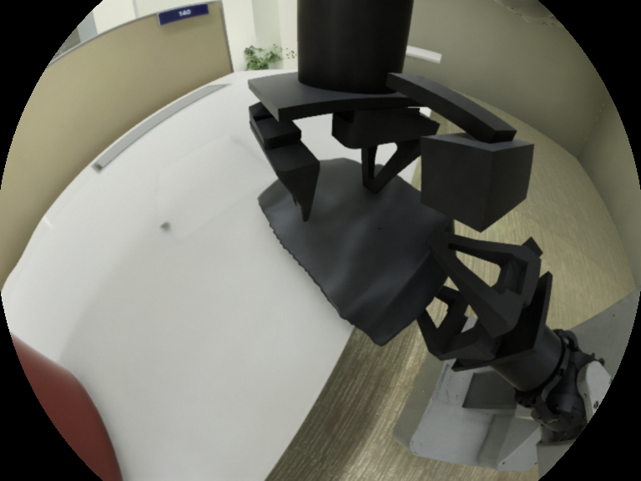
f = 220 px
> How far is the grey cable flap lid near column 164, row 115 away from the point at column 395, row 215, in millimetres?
Around 683 millimeters.
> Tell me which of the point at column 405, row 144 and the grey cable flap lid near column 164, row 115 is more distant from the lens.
The grey cable flap lid near column 164, row 115.
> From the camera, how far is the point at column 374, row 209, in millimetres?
Around 175 millimeters.
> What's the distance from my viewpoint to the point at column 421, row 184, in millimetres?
Around 65 millimeters.
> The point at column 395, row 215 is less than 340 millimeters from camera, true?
Yes.
